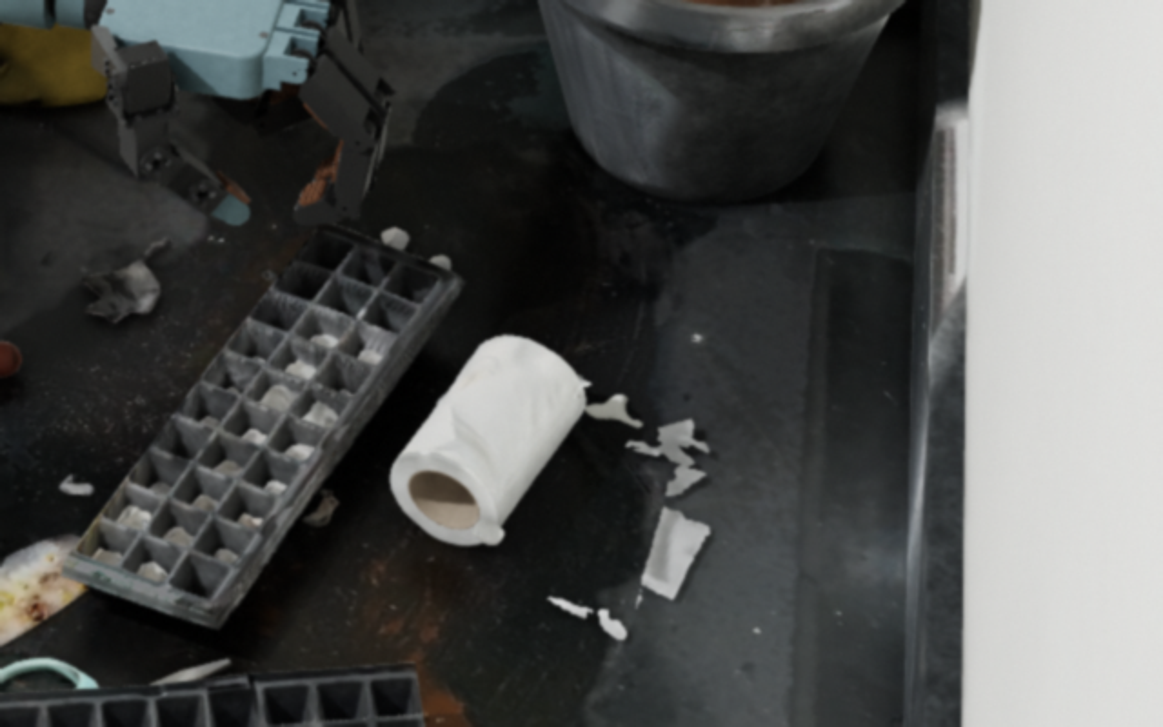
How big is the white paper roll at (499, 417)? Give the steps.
True size ≈ 11.8 cm
Opposite edges: (427, 532), (545, 347)
Size in pixels = √((545 − 427)² + (532 − 347)²) = 219 px
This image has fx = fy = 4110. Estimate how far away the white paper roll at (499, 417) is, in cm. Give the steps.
Depth = focal length × true size / size in pixels = 4110 × 11.8 / 219 = 221.5 cm
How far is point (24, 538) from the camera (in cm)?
215.8
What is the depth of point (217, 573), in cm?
210.7
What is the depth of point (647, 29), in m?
2.225
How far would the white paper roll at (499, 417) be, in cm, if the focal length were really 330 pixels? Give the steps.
Depth = focal length × true size / size in pixels = 330 × 11.8 / 219 = 17.8 cm
